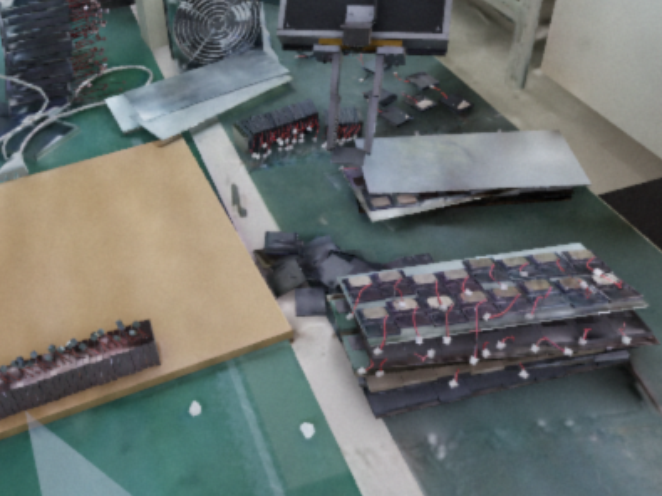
Prompt: What's the camera's distance to the spot at pixel (429,243)?
Response: 70.1 cm

Prompt: depth of the spot at pixel (25,76)
Response: 79.4 cm

Prompt: In this picture, how far from the camera is the spot at pixel (349,347)?
Response: 55.8 cm

